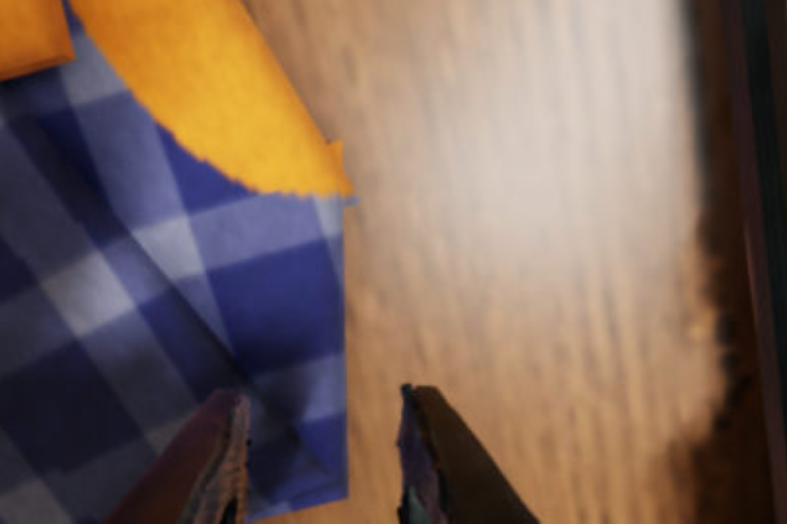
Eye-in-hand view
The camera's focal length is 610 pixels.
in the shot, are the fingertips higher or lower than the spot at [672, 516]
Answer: higher
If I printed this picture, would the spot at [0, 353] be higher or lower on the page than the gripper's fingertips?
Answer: higher
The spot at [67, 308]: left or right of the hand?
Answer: left
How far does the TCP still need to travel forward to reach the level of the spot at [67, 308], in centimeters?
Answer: 3 cm
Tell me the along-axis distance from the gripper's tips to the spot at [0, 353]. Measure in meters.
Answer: 0.03 m
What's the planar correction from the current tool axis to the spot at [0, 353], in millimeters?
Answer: 66 mm to the left / 11 mm down
